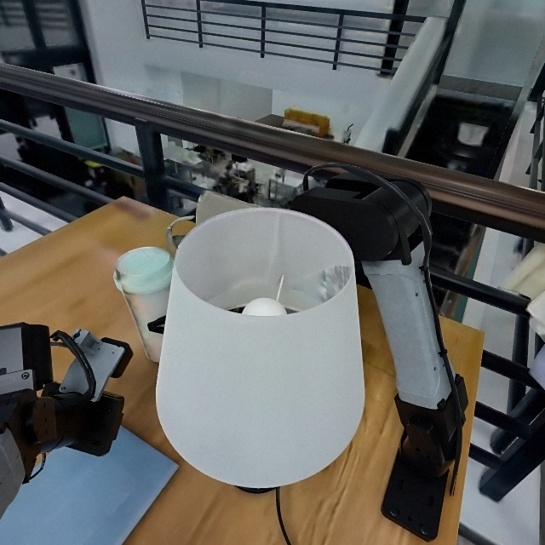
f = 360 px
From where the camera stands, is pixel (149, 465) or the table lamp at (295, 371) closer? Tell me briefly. The table lamp at (295, 371) is nearer.
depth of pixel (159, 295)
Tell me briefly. I'd estimate 54.9 centimeters.
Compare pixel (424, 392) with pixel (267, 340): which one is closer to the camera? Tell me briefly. Pixel (267, 340) is closer.
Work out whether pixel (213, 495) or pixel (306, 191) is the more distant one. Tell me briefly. Pixel (213, 495) is farther.
